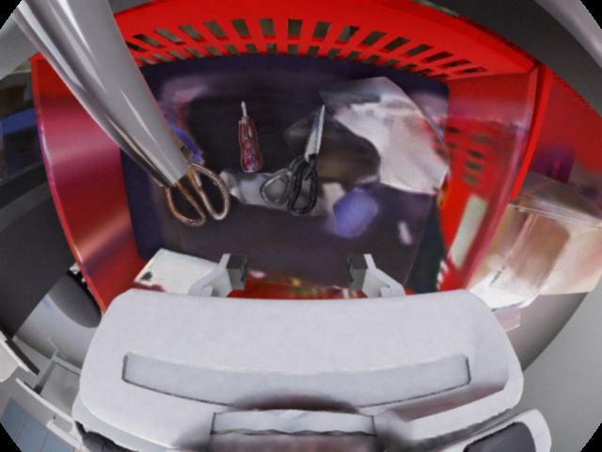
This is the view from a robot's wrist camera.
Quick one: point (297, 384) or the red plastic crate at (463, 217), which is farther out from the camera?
the red plastic crate at (463, 217)
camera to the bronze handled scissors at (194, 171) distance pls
0.337 m
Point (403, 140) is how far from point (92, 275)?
0.520 m
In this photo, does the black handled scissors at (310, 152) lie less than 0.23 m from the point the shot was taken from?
no
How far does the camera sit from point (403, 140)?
0.317 m
